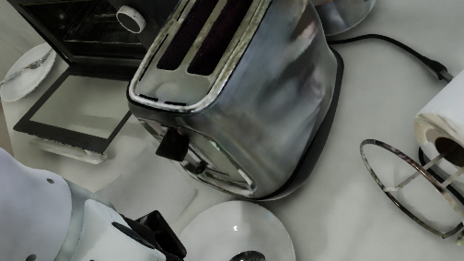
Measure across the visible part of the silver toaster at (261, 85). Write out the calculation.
True span ≈ 24.3 cm
Opposite edges: (162, 26), (331, 127)
Span in pixels = sqrt((331 - 162)^2 + (127 - 26)^2) = 197 px
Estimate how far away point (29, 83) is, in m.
0.93
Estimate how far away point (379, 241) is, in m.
0.42
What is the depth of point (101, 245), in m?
0.24
